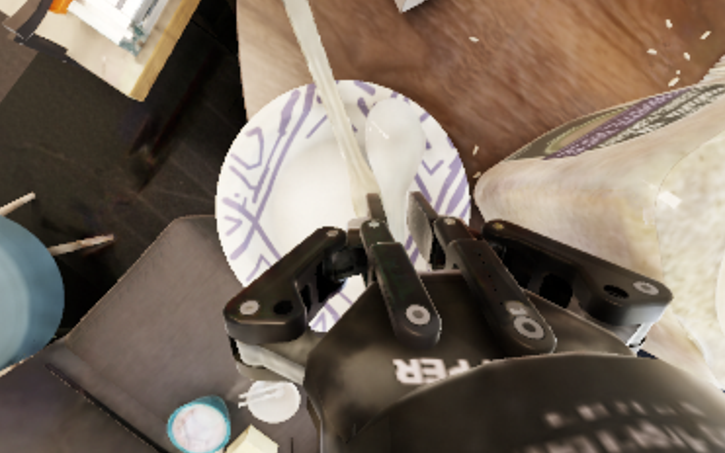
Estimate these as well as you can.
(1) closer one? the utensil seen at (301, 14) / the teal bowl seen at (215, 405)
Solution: The utensil
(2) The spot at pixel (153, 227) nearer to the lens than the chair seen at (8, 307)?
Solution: No
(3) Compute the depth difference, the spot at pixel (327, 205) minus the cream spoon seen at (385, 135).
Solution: About 4.4 centimetres
